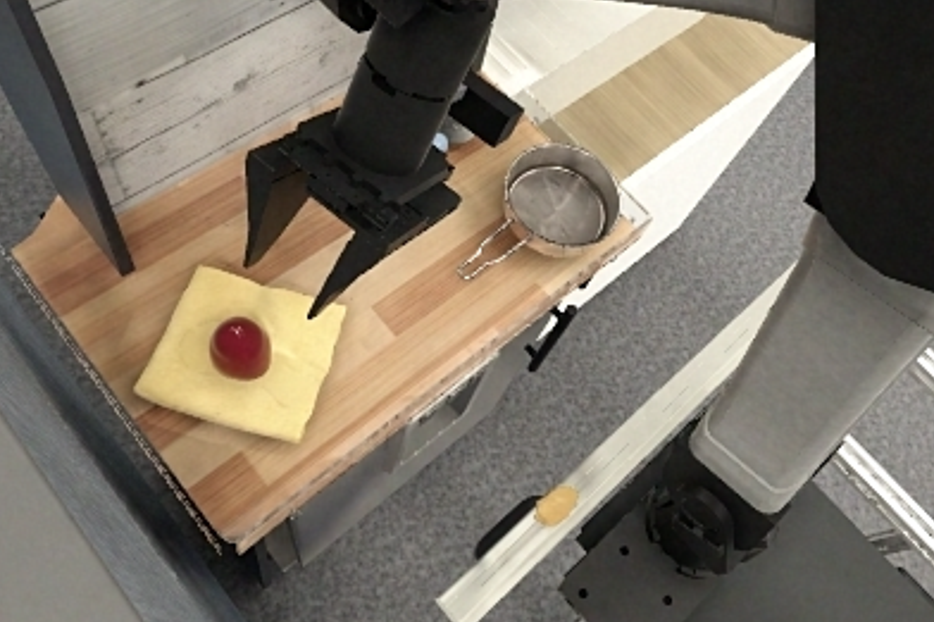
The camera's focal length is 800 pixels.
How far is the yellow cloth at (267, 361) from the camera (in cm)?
54.9
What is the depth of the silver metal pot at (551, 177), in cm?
65.2
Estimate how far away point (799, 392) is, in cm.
34.0
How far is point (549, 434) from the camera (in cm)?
121.0
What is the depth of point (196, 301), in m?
0.566
